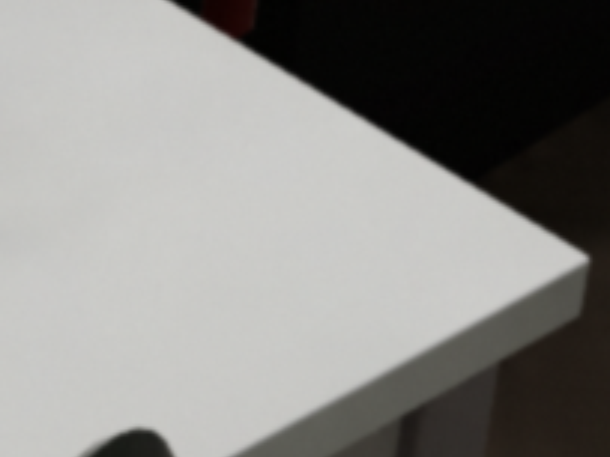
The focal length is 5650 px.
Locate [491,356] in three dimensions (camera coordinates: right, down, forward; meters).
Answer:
(0.059, 0.040, 1.774)

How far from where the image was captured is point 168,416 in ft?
5.568

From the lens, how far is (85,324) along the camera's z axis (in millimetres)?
1731

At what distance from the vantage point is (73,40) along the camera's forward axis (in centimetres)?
186.1

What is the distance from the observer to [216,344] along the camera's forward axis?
68.12 inches

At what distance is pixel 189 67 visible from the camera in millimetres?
1856

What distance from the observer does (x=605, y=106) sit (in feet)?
10.594

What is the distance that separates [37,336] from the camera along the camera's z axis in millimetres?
1723

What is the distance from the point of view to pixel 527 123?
309.7 centimetres

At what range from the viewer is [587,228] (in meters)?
3.125

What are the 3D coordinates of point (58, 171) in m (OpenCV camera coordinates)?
(-0.078, -0.018, 1.797)
